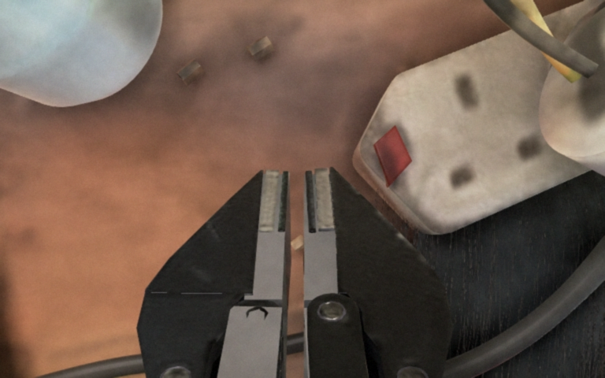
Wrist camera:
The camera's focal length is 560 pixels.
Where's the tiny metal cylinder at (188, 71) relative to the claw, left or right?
left
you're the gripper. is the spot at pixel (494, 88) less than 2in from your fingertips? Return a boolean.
false
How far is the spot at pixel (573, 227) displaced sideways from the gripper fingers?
right 8.8cm
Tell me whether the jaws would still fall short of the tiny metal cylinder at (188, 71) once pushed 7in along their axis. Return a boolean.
false
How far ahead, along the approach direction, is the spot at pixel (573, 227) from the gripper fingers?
around 4.1cm
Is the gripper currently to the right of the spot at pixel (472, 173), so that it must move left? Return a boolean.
false
